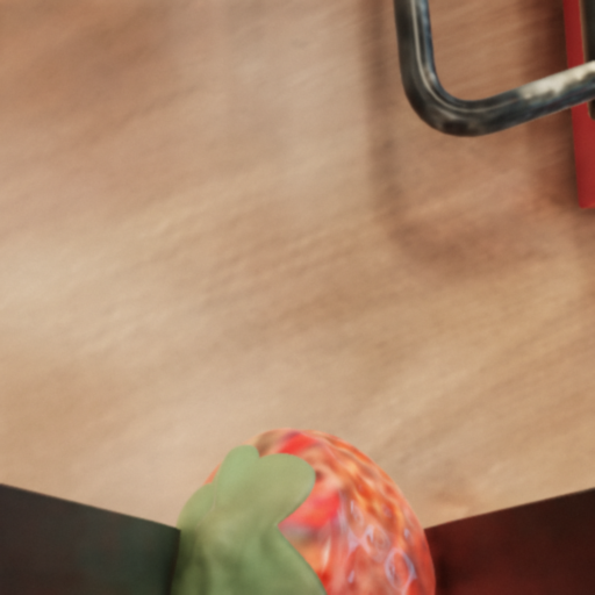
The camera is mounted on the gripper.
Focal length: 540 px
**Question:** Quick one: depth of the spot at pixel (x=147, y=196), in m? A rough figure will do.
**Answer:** 0.16 meters.

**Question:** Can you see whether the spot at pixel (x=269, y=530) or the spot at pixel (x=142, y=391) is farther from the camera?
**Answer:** The spot at pixel (x=142, y=391).

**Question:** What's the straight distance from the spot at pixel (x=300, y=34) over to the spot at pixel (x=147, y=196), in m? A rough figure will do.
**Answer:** 0.07 meters.

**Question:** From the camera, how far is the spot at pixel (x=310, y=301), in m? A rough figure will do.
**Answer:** 0.16 meters.

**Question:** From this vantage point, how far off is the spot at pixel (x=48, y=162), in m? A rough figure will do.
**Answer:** 0.16 meters.

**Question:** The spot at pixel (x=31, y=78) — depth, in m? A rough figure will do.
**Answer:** 0.16 meters.

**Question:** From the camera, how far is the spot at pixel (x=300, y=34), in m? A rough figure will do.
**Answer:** 0.17 meters.

